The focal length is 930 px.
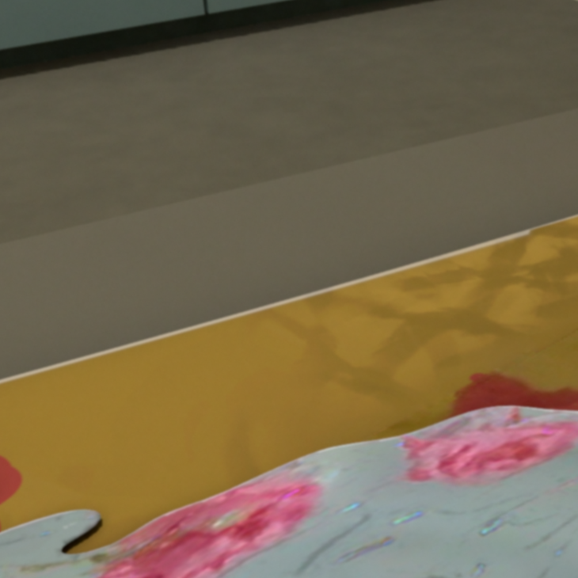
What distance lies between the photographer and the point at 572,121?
1.07 metres

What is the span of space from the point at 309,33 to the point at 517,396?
922 millimetres

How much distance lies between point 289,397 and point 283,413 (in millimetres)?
18

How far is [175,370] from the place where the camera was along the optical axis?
0.71 m

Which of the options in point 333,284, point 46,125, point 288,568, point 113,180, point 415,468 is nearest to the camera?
point 288,568

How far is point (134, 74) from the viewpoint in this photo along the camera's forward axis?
1.33m

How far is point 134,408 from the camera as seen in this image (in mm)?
677

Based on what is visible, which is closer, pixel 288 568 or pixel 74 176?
pixel 288 568

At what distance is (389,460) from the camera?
560 millimetres

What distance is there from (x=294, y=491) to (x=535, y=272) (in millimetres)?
343

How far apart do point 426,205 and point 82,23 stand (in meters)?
0.67

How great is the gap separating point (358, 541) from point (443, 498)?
56 millimetres

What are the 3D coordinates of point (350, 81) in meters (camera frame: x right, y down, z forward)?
(0.083, -0.280, 1.240)

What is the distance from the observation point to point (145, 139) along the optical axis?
112.1cm

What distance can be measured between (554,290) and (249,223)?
31.1 cm

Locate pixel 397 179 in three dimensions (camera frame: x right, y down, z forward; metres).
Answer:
(0.115, -0.116, 0.977)

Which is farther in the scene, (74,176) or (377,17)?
(377,17)

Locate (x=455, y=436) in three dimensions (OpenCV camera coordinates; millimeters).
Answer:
(105, 93, 579)

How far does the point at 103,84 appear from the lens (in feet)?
4.27

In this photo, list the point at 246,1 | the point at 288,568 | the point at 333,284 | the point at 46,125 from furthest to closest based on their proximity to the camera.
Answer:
the point at 246,1
the point at 46,125
the point at 333,284
the point at 288,568

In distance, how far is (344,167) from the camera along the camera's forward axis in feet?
3.32

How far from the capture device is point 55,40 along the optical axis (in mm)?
1340

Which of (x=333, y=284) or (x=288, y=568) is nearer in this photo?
(x=288, y=568)
